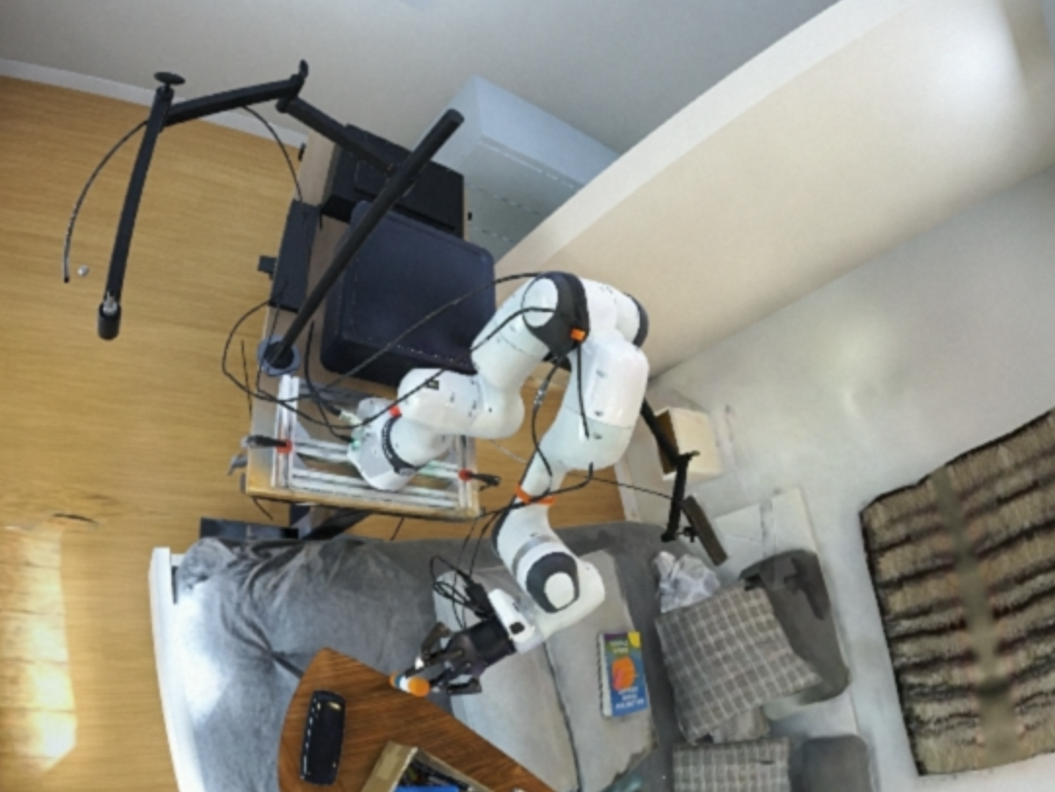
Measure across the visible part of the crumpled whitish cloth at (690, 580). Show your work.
True span: about 23.6 cm
Edge pixels: (659, 582), (719, 579)
Span in the image = sqrt((719 - 659)^2 + (582 - 579)^2) = 60 px
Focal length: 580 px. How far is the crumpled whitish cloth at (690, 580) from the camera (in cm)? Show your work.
Depth = focal length * true span / span in the image = 580 * 23.6 / 60 = 228.1 cm
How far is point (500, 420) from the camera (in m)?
1.032
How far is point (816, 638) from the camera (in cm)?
212.2
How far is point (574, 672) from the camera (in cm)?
147.1
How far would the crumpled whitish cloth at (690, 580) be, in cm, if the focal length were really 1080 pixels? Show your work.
Depth = focal length * true span / span in the image = 1080 * 23.6 / 60 = 424.8 cm
